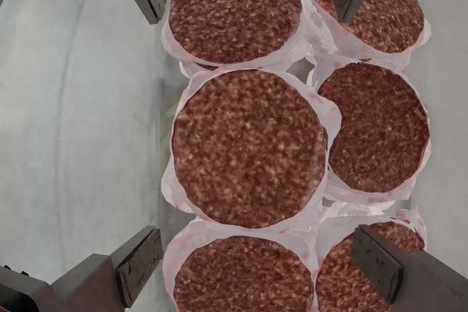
The axial distance from the jaws to point (167, 102) is 0.16 m.
Point (281, 3) lies ahead of the gripper tips, along the gripper axis, by 0.12 m.
The side of the gripper that point (281, 3) is on is the right.
Along where the gripper points, the separation between its tips and point (91, 202) is 0.03 m.
To face point (167, 102) head-on, the arm should shift in its camera frame up.
The alignment correction needed for point (91, 202) in the tool frame is 0.10 m left and 0.01 m up.
